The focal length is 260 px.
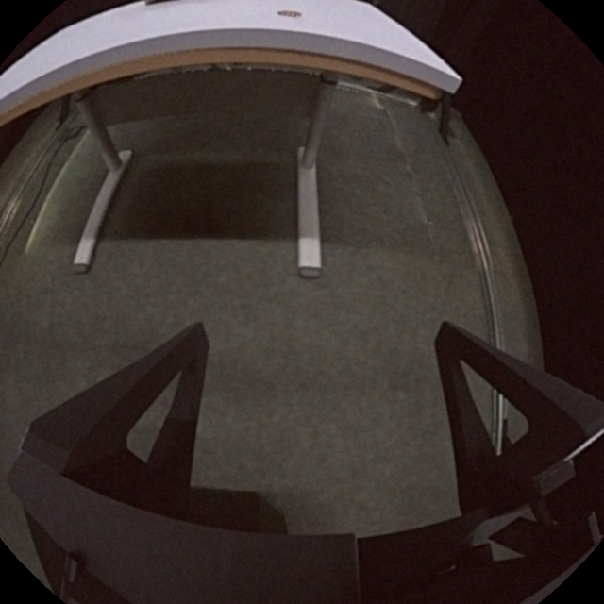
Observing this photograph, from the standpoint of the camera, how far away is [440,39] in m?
0.764

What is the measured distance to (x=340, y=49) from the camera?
6.24 inches

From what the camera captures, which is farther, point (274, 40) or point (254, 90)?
point (254, 90)

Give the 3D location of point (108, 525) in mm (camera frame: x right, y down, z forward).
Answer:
(-31, 35, 23)

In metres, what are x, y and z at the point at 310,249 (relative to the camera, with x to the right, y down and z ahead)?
(0.024, -0.143, 0.710)

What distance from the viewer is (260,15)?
15.5 centimetres

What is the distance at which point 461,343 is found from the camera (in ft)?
0.280

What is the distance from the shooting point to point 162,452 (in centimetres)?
7.6

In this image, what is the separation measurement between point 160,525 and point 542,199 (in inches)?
46.69

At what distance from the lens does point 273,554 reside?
23mm

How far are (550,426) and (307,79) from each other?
2.540 feet

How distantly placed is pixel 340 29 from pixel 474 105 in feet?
4.704

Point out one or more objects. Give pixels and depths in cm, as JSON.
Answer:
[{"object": "white tabletop", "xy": [324, 23], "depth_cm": 16.3}]

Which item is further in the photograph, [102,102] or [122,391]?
[102,102]

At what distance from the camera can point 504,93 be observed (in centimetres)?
68.8

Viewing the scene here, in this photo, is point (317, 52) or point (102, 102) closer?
point (317, 52)

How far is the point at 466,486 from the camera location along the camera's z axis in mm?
69

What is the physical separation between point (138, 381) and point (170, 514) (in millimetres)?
50
